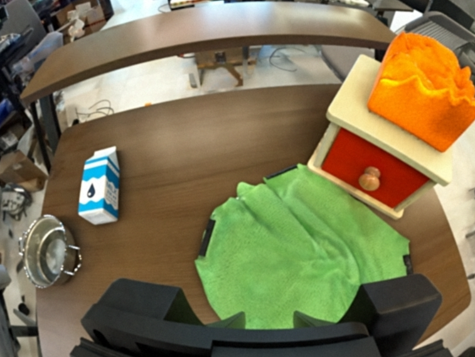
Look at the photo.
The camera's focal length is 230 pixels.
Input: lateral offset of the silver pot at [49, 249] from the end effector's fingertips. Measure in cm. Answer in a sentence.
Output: Taken left-right from the claw, the silver pot at [49, 249] is located 30.9cm left.
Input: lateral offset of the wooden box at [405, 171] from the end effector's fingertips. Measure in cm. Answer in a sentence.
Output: Taken left-right from the claw, the wooden box at [405, 171] is located 14.4cm right.
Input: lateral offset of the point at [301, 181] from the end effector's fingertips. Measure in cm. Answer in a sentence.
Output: Taken left-right from the claw, the point at [301, 181] is located 4.3cm right.
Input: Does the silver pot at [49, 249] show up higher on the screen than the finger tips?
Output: Yes.
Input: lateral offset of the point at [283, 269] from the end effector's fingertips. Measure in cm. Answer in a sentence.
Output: Taken left-right from the claw, the point at [283, 269] is located 1.7cm right.
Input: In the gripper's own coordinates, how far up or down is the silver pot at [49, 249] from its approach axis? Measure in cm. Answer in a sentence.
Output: The up/down move of the end effector in its own frame that lines it up with the silver pot at [49, 249] is 3.0cm down.
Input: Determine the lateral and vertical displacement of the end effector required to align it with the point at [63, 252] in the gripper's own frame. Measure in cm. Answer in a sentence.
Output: The sideways and vertical offset from the gripper's axis to the point at [63, 252] is 27.7cm left and 3.1cm down.
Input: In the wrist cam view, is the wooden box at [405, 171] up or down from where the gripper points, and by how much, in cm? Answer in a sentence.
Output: In the wrist camera image, the vertical offset of the wooden box at [405, 171] from the gripper's pointing line is 7.7cm up.
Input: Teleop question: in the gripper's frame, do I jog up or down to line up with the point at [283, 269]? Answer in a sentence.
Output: In the end effector's frame, the vertical direction toward the point at [283, 269] is down.
